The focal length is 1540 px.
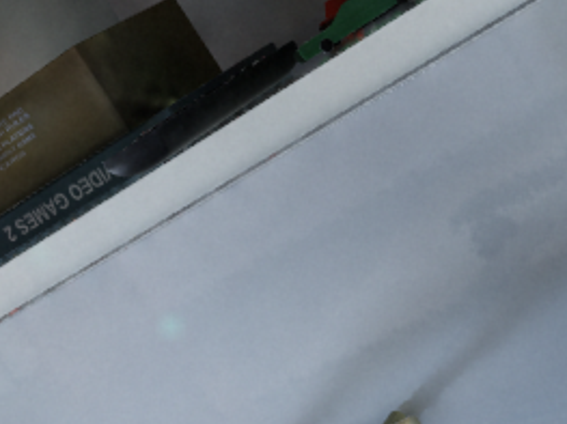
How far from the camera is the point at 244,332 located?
0.72m

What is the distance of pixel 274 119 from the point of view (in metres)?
0.69

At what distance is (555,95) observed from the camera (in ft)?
2.02

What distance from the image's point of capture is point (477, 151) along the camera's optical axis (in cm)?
63.9

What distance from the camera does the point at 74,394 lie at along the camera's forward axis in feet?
2.55

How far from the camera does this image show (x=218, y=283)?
717 millimetres

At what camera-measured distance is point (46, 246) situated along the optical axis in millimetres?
763

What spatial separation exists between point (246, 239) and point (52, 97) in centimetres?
21.7

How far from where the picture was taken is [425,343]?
0.68 meters

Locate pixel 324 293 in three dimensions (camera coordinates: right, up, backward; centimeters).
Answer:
(1.8, -3.7, -69.5)

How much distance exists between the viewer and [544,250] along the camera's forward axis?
643 millimetres

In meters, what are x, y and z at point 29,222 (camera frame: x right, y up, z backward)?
(-0.146, -0.006, -0.898)

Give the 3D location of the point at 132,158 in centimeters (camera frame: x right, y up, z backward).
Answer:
(-7.0, 2.5, -72.9)
